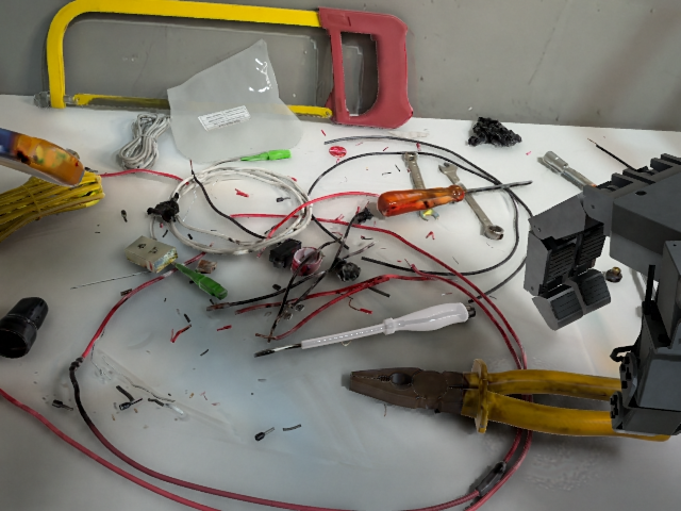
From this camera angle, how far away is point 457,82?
2.427 ft

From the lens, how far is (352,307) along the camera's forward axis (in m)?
0.49

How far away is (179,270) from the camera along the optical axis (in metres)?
0.50

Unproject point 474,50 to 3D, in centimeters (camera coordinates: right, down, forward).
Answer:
(16.7, -25.6, 71.3)

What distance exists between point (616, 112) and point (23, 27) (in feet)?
2.49

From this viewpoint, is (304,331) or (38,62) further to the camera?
(38,62)

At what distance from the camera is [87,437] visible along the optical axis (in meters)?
0.38

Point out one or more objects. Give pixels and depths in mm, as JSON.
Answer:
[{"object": "translucent plastic bag", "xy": [205, 131], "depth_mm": 659}, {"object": "yellow handled pliers", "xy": [485, 400], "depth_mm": 392}, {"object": "white fibre cable coil", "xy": [226, 251], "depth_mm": 511}, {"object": "steel wrench", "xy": [490, 233], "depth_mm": 574}, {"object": "utility knife", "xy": [40, 159], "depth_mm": 262}, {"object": "black block", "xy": [291, 248], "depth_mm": 516}]

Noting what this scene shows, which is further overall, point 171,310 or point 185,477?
point 171,310

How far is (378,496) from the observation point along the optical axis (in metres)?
0.36

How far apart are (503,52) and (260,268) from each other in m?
0.44

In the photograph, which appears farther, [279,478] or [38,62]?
[38,62]

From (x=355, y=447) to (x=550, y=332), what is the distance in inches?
8.14

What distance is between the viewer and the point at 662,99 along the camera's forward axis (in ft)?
2.55

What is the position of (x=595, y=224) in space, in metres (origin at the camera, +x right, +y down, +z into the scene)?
(0.151, -0.019, 0.337)

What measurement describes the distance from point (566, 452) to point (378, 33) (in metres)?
0.49

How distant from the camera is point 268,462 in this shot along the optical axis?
1.230 feet

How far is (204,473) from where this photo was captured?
36.5 centimetres
